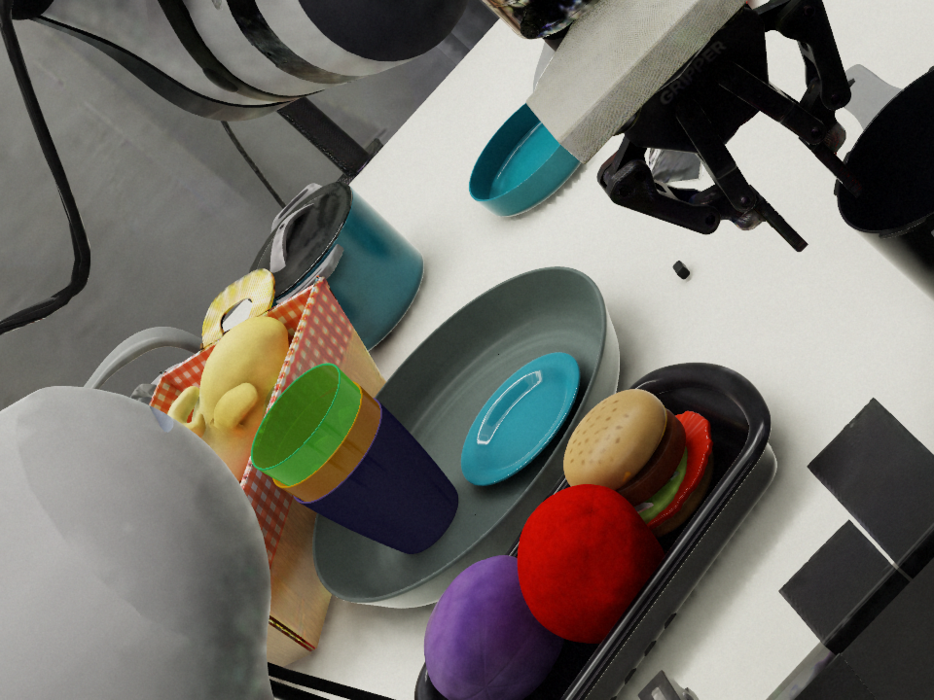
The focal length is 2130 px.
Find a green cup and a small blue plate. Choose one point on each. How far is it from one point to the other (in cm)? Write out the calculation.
Green cup: at (305, 405), depth ~ 131.4 cm
Small blue plate: at (501, 453), depth ~ 131.4 cm
Offset across the image ~ 12.4 cm
Depth offset = 131.4 - 131.4 = 0.0 cm
Straight-line distance = sqrt(offset across the image**2 + depth offset**2) = sqrt(12.4**2 + 0.0**2) = 12.4 cm
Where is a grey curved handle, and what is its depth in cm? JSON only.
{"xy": [138, 343], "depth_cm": 155.9}
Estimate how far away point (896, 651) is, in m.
0.936
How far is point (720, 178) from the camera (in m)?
1.011
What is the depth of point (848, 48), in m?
1.340
